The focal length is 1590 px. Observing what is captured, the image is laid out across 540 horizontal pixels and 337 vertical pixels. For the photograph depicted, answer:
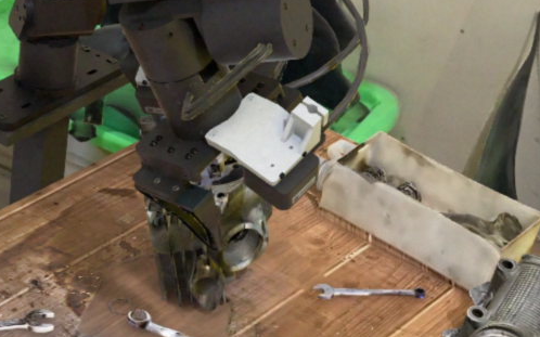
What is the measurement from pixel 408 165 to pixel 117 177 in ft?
0.98

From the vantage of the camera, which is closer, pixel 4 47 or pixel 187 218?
pixel 187 218

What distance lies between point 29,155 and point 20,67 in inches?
4.23

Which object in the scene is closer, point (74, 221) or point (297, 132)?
point (297, 132)

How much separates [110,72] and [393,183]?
0.35 m

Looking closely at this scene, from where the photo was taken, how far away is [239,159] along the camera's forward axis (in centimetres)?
110.8

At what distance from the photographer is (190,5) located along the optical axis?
42.50 inches

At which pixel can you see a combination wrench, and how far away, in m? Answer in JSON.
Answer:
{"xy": [156, 328], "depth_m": 1.410}

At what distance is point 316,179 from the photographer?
1128 millimetres

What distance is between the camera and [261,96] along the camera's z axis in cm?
116.0

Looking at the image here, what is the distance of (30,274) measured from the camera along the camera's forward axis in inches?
57.45

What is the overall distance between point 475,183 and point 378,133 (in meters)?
0.12

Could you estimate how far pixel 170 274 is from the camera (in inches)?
56.76

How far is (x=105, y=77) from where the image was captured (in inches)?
69.34

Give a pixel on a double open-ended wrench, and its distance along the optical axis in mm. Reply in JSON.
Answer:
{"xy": [31, 318], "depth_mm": 1396}

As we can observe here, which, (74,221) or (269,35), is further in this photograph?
(74,221)

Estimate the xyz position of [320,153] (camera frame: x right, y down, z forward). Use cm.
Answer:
(5.5, -1.6, 172.3)

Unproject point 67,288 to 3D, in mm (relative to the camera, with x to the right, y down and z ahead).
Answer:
(-184, 110, 1449)

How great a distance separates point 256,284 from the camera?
1.50m
